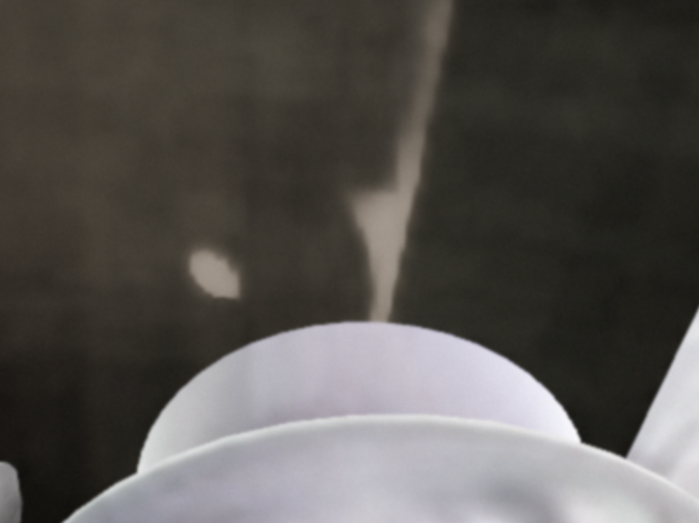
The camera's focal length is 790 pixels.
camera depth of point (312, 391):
111 millimeters.
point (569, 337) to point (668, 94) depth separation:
40 millimeters.
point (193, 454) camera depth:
80 millimeters.
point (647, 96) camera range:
231 millimeters.
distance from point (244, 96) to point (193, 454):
158 millimeters.
